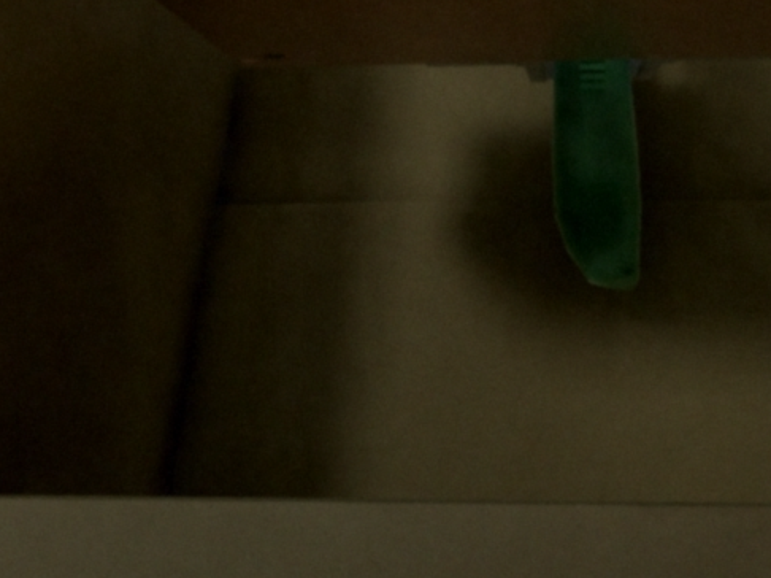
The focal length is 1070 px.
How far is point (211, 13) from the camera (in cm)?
18.8
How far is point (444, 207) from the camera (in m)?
0.32
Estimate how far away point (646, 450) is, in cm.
28.2
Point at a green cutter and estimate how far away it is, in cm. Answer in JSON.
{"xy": [609, 213], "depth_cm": 27.3}
